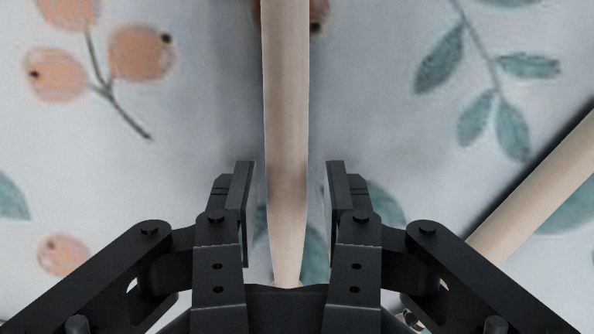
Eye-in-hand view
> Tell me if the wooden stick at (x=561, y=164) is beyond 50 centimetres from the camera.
no
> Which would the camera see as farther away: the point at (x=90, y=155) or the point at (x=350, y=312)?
the point at (x=90, y=155)
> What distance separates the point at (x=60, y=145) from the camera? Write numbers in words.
twenty-two centimetres
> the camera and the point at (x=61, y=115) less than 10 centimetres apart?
no
